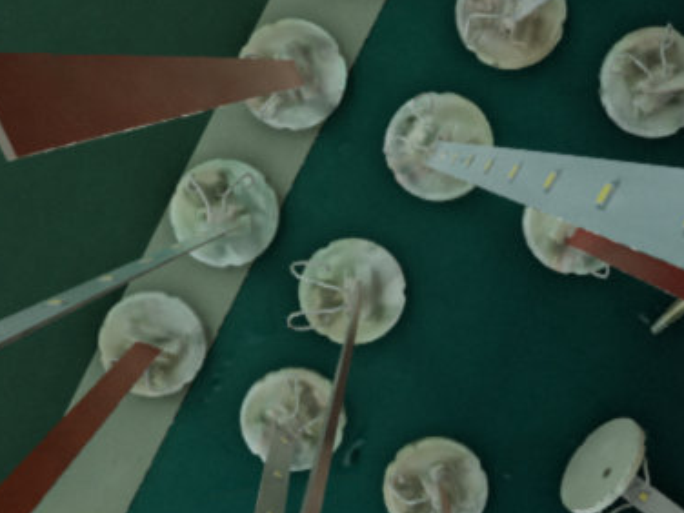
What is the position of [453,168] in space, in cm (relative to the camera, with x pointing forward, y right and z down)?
(29.0, 3.1, -2.5)

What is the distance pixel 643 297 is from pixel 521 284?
0.05 metres

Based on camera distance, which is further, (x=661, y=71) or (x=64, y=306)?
(x=661, y=71)

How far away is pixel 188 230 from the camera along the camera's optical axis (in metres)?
0.39

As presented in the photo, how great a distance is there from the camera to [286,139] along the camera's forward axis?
1.279ft

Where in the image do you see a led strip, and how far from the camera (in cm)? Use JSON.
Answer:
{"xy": [512, 10], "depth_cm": 37.0}

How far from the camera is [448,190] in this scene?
1.266 feet

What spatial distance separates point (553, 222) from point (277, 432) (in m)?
0.13

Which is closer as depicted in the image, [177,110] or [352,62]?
[177,110]

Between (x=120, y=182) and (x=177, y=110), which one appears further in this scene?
(x=120, y=182)

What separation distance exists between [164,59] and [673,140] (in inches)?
10.50

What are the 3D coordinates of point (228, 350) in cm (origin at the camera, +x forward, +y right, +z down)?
(40.2, -4.3, 3.6)

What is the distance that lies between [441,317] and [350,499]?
0.262ft

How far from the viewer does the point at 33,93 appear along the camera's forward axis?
0.338 feet

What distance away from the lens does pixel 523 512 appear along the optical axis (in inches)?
16.02

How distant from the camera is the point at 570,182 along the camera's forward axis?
15.3 centimetres

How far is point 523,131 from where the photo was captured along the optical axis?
38.7cm

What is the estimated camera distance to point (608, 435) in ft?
1.27
